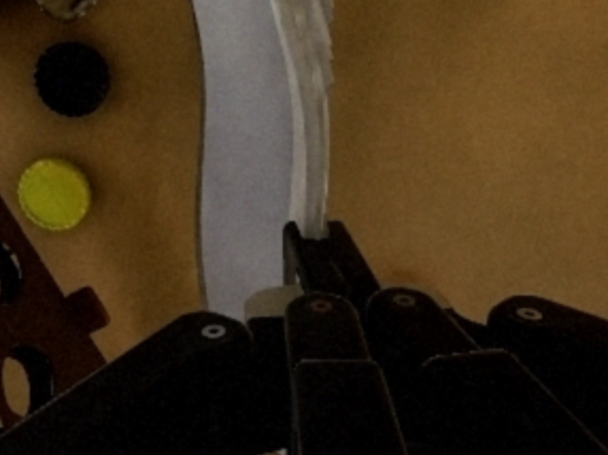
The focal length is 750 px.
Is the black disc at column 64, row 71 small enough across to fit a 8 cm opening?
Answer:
Yep
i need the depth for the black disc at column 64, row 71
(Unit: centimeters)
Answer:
The distance between the lens and the black disc at column 64, row 71 is 31.0 cm.
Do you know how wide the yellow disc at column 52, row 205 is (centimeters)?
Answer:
A grasp on the yellow disc at column 52, row 205 requires a jaw opening of about 3.2 cm.
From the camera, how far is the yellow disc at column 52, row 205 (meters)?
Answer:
The camera is separated from the yellow disc at column 52, row 205 by 0.329 m.
